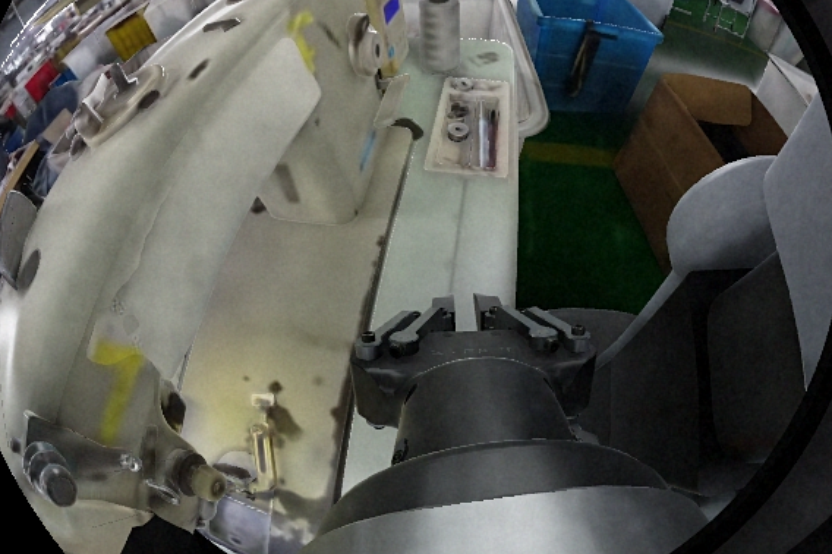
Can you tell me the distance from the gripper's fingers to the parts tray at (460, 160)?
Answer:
It measures 20.0 cm.
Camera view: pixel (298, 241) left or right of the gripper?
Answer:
Left, as far as I can tell.
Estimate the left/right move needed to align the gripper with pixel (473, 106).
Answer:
From here, 2.3 cm to the right.
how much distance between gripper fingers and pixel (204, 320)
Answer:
I estimate 26.1 cm.
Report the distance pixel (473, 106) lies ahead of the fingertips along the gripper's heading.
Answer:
Approx. 23.0 cm.
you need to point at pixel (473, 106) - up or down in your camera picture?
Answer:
Up, in its own frame.
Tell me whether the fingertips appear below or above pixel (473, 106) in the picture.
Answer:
The fingertips appear below pixel (473, 106) in the picture.
